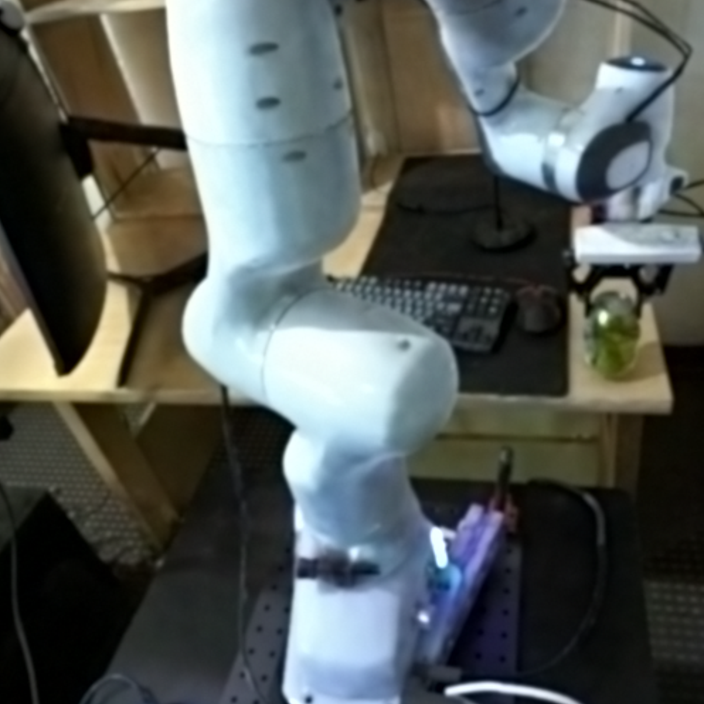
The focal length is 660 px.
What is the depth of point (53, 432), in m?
2.193
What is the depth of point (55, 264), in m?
0.909
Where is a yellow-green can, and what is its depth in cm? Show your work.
Location: (612, 322)
Edges: (612, 290), (612, 376)
Size in the image = 376 - 290 = 86 px
True size: about 12.6 cm
Distance = focal length * true size / size in the image = 660 * 12.6 / 86 = 96.7 cm
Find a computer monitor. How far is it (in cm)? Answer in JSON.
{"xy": [40, 233], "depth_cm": 87.3}
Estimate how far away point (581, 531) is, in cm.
81.0
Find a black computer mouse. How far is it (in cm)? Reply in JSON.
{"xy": [540, 312], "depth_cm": 105.9}
